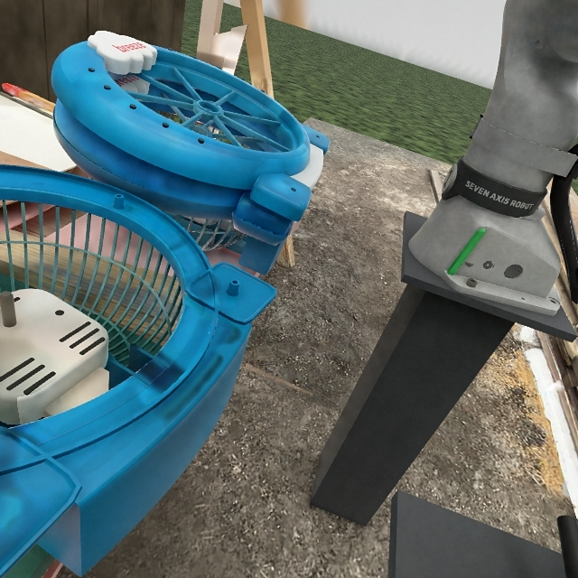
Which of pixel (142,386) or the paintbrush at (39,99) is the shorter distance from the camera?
pixel (142,386)

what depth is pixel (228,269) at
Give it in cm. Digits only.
33.6

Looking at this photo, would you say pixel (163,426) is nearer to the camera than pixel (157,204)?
Yes.

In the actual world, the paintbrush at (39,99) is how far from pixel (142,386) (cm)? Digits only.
67.4

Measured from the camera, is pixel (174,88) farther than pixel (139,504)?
Yes.

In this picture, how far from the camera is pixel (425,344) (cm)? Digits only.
67.7

